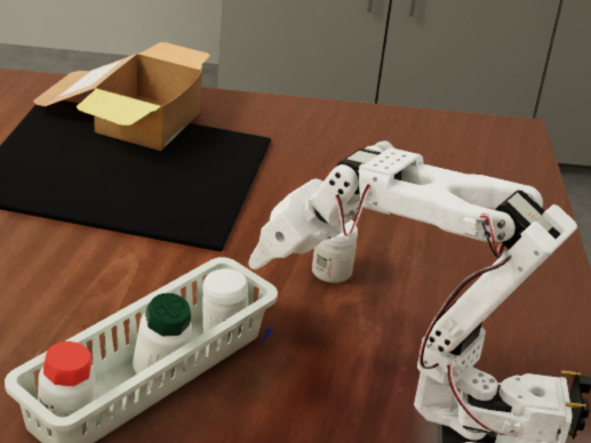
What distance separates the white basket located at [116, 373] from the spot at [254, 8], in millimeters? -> 1758
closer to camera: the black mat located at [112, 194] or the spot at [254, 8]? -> black mat located at [112, 194]
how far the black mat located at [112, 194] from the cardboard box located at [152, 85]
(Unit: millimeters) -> 222
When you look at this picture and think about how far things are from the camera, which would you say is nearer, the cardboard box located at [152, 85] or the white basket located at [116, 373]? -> white basket
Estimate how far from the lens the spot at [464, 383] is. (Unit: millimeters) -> 897
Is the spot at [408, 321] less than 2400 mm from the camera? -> yes
